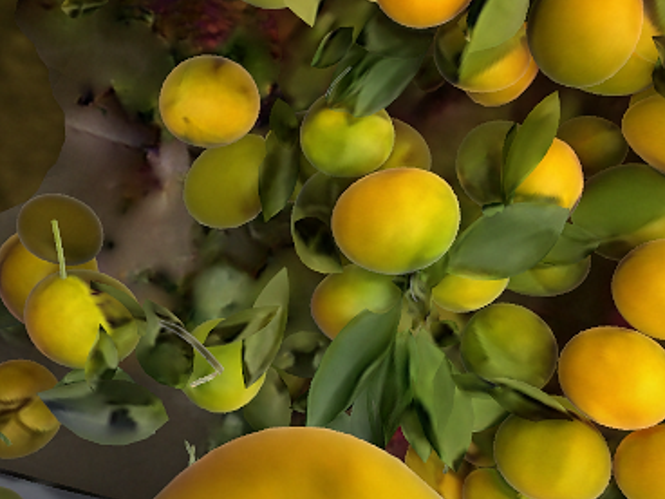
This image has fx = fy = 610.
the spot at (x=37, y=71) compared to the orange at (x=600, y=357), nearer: orange at (x=600, y=357)
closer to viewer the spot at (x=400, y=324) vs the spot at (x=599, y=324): spot at (x=400, y=324)
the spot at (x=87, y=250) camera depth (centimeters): 31
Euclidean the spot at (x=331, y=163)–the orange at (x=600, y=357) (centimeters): 17
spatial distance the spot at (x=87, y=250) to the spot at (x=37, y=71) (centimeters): 19
